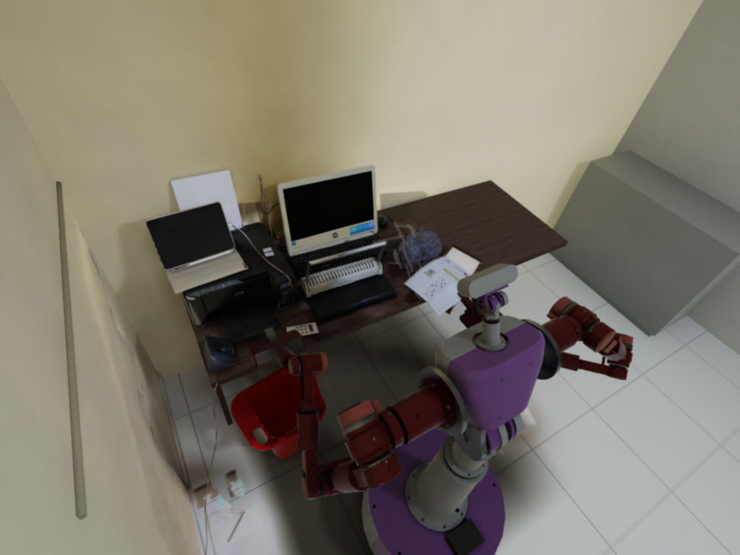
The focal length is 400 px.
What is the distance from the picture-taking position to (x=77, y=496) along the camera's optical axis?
632 mm

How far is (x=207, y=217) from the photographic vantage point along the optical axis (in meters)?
1.45

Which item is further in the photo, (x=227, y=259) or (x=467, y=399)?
(x=227, y=259)

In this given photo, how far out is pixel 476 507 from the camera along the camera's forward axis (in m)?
1.62

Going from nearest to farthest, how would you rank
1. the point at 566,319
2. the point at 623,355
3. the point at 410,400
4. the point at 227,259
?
1. the point at 410,400
2. the point at 566,319
3. the point at 623,355
4. the point at 227,259

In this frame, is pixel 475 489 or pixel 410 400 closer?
pixel 410 400

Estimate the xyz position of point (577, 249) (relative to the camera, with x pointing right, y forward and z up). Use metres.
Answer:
(1.553, 3.020, 0.208)

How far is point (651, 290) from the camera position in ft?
8.65

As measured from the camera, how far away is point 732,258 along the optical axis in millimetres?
2204

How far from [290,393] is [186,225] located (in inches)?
39.29

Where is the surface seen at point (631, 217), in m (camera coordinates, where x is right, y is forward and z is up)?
(1.688, 2.604, 0.389)

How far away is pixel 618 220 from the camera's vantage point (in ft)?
8.81

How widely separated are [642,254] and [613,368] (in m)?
1.56

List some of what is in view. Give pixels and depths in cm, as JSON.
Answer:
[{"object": "dark wedge-shaped electronic gadget", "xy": [215, 360], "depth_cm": 133.4}, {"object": "white printed paper", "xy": [436, 280], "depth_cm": 161.3}, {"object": "black printer", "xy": [261, 285], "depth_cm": 150.4}]

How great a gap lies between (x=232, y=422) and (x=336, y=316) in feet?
3.07

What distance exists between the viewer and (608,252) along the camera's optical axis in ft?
9.23

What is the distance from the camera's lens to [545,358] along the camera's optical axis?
1.10 meters

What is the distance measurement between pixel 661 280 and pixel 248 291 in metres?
2.54
